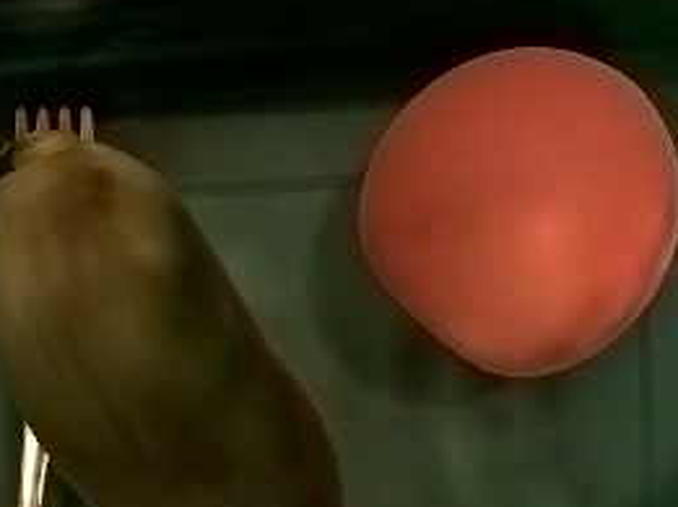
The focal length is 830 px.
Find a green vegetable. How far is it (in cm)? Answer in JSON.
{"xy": [261, 484], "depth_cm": 9.4}
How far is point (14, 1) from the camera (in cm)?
17.1
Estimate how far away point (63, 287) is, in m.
0.08
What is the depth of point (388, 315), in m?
0.21
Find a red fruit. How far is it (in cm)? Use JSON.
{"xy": [502, 157], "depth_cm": 14.8}
